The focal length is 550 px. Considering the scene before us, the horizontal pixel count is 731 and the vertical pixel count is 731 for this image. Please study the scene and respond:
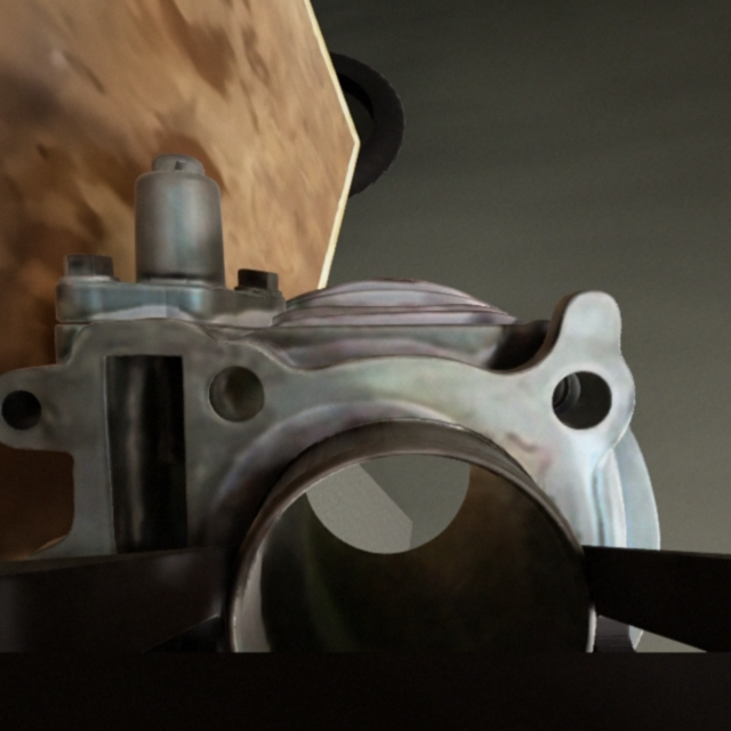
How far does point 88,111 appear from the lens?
0.205 meters

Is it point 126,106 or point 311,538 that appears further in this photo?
point 126,106

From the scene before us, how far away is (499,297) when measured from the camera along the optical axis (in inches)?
41.08

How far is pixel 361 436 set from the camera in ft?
0.300

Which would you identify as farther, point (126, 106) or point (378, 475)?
point (378, 475)

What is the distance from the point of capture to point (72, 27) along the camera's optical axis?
198 mm

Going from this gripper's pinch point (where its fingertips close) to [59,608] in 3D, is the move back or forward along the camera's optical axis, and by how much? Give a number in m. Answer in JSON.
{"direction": "back", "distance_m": 0.056}

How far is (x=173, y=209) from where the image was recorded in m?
0.113

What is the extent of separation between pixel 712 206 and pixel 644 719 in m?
1.200

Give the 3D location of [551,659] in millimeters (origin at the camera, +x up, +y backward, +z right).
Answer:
(-12, -23, 8)

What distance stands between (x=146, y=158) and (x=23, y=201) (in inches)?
2.60

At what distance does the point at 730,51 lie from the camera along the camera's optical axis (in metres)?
1.166

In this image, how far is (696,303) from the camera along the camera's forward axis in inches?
36.42

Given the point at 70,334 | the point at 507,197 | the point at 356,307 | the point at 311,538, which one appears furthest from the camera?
the point at 507,197

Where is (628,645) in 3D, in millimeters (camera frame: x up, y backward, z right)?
(-43, -85, 41)

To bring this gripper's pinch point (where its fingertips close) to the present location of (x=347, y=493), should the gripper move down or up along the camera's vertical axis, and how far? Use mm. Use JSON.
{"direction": "down", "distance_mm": 97}

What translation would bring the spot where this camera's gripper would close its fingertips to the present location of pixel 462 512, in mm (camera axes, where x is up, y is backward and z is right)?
(-6, -72, 24)

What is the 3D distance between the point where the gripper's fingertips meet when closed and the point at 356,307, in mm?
60

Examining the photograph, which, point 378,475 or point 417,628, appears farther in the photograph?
point 378,475

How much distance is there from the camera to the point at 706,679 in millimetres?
22

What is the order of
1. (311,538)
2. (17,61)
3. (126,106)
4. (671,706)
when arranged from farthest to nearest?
(126,106) → (17,61) → (311,538) → (671,706)

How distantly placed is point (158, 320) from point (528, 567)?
0.086 metres

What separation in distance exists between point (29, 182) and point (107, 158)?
1.53 inches

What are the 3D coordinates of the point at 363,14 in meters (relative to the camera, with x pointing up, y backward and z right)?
(1.054, -1.660, -0.005)

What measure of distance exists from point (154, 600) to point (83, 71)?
0.690 feet

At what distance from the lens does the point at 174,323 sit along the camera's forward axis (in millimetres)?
98

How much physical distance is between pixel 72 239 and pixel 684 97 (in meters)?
1.317
